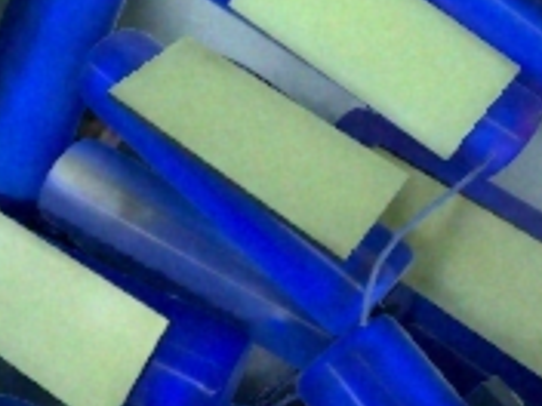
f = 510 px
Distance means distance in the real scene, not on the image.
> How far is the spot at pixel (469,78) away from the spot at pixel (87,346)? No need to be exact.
~7 centimeters
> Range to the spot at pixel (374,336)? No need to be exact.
Somewhere near 7 centimeters.
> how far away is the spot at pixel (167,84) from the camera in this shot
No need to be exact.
It's about 8 centimeters away.
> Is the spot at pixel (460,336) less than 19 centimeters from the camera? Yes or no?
yes
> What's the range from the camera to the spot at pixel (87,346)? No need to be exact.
The depth is 8 centimeters.
